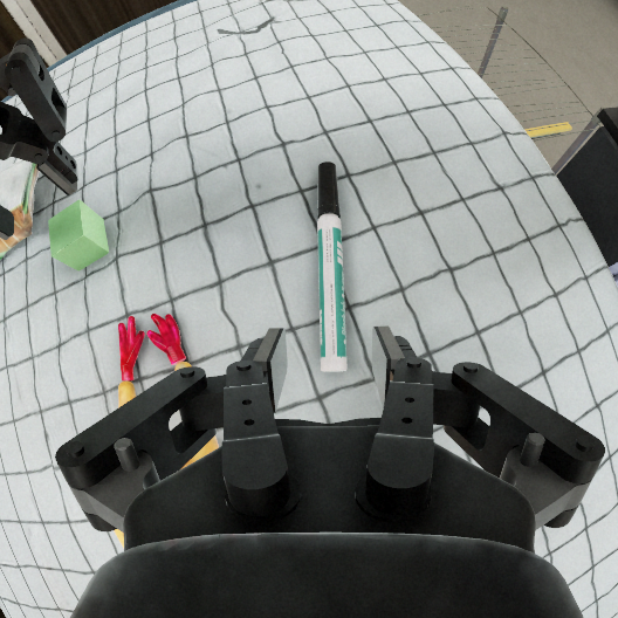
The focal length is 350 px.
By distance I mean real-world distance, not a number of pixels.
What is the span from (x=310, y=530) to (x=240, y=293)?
0.638 ft

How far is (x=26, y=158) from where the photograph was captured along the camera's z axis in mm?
139

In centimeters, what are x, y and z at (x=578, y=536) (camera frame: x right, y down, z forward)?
(20.7, 18.3, 17.5)

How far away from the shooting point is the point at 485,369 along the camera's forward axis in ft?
0.341

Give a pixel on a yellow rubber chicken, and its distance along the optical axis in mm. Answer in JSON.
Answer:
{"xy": [130, 345], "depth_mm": 222}

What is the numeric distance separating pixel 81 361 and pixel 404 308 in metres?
0.242

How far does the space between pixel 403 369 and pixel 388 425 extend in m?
0.038

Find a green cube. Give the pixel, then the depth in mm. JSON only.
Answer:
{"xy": [70, 226], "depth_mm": 217}

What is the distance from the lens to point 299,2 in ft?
1.034

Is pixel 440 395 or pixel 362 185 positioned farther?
pixel 362 185

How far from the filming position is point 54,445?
21.9 cm

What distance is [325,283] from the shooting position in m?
0.217

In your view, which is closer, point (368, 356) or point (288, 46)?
point (368, 356)

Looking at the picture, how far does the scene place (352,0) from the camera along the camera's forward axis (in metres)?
0.309

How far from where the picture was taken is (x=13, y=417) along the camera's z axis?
0.226 meters

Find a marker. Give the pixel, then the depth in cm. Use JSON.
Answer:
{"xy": [331, 277], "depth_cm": 21.7}

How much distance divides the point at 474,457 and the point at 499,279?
16.9 centimetres

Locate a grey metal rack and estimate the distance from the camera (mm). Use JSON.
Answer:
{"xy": [501, 18], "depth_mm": 506}

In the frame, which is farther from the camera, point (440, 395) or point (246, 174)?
point (246, 174)

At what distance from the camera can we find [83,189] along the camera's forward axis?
0.267 metres

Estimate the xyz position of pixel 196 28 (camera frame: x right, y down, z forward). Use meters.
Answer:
(-0.143, -0.339, 0.316)
